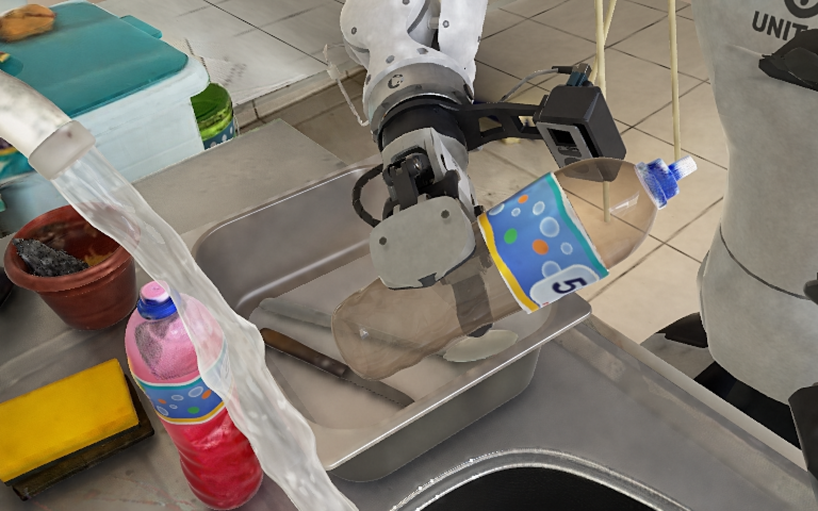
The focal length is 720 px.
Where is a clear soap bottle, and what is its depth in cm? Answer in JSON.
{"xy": [565, 236], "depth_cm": 37.5}
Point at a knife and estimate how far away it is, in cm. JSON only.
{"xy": [339, 369], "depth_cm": 68.2}
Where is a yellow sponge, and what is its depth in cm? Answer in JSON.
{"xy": [56, 411], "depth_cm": 62.6}
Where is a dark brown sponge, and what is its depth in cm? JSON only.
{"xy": [47, 479], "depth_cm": 61.0}
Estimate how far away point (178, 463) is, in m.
0.628
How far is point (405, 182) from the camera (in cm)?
42.0
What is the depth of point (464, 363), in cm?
69.1
